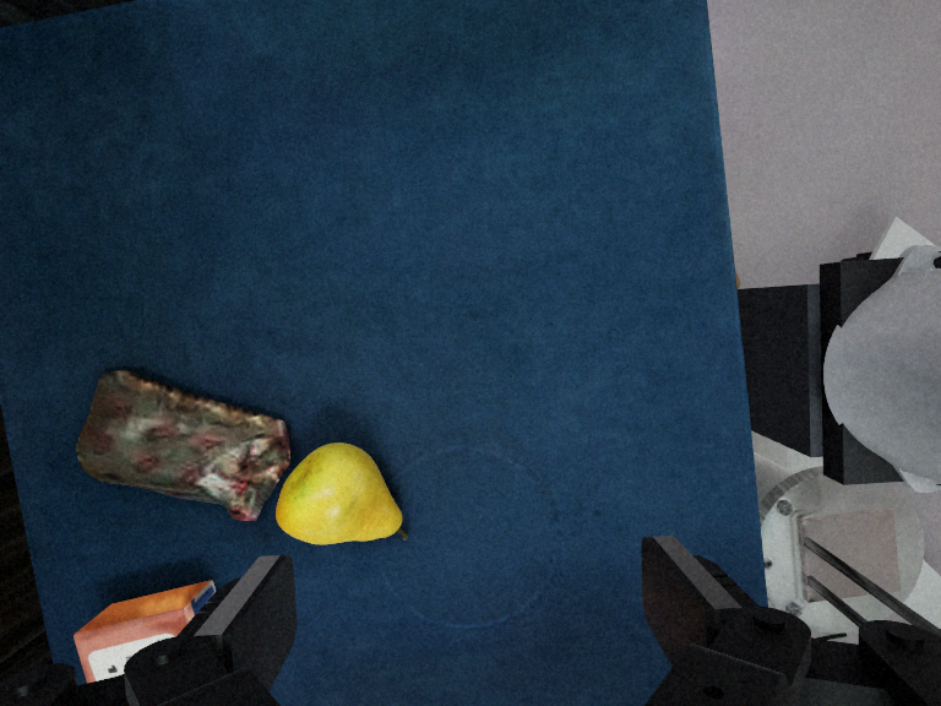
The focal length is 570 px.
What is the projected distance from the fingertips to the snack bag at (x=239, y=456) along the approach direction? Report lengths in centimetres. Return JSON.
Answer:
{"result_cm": 29.8}
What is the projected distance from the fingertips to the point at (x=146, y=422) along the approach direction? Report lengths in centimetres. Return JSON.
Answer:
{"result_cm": 30.3}
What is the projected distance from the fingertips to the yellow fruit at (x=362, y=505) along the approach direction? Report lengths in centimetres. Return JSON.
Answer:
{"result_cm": 25.9}
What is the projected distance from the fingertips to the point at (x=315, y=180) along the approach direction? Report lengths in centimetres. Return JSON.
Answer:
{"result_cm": 31.9}
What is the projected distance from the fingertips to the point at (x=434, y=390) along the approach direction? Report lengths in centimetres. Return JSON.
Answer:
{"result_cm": 31.8}
